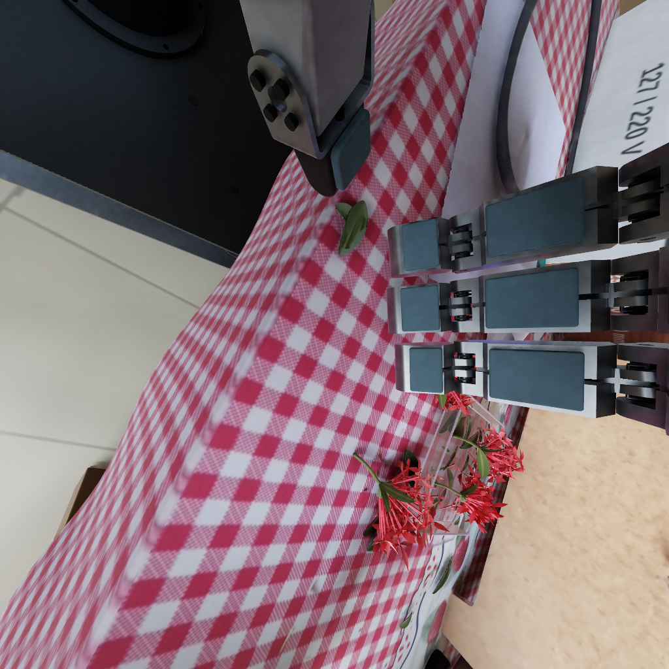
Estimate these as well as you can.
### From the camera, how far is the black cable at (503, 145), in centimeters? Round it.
20 centimeters.

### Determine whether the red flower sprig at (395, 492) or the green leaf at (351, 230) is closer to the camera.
The green leaf.

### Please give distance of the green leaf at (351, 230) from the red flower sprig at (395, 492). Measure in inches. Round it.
6 inches.

